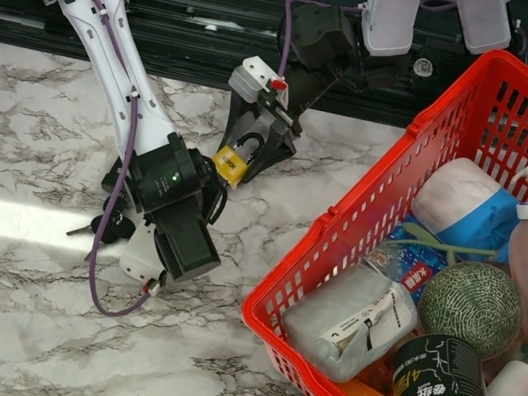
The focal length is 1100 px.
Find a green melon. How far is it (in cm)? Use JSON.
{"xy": [493, 308], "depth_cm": 123.4}
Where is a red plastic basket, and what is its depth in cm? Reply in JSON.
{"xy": [513, 69], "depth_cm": 126.9}
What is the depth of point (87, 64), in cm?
152.7
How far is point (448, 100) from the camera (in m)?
1.24
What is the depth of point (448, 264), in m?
1.33
